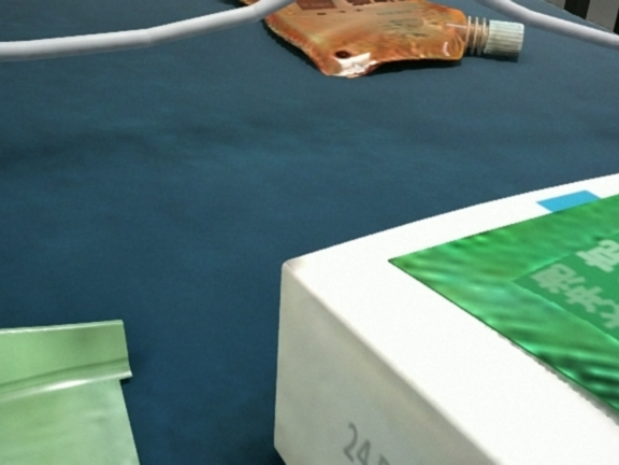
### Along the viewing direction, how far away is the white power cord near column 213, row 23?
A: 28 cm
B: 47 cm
A

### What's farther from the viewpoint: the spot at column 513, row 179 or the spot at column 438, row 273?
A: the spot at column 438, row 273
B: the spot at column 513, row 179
B

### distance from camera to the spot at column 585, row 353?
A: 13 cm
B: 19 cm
A

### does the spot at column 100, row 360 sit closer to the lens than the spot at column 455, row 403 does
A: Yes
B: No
B

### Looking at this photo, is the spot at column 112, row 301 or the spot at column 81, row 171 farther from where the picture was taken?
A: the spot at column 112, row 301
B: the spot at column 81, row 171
B

